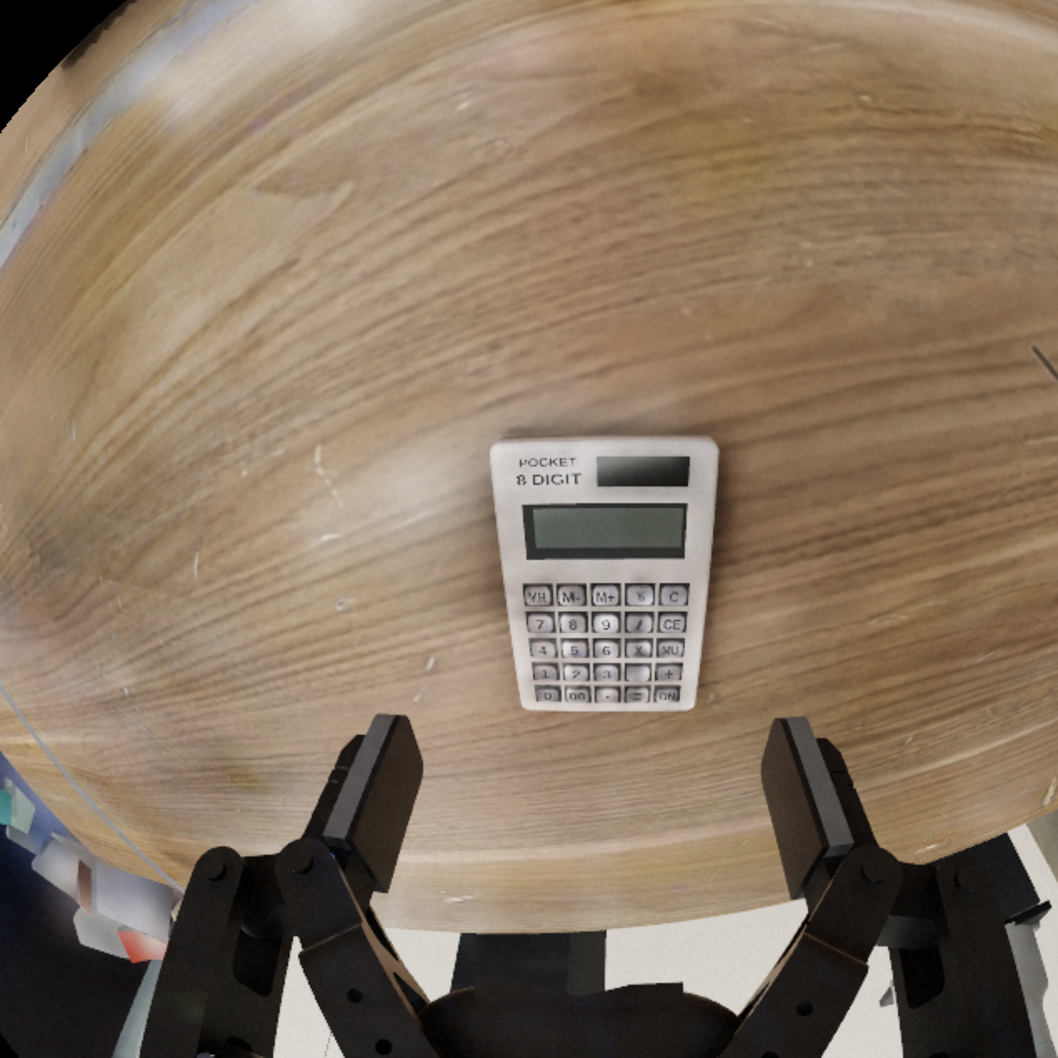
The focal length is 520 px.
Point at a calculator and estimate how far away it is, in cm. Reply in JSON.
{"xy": [590, 573], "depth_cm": 13.6}
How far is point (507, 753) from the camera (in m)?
0.18
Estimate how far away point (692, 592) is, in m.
0.14
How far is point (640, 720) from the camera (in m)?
0.17
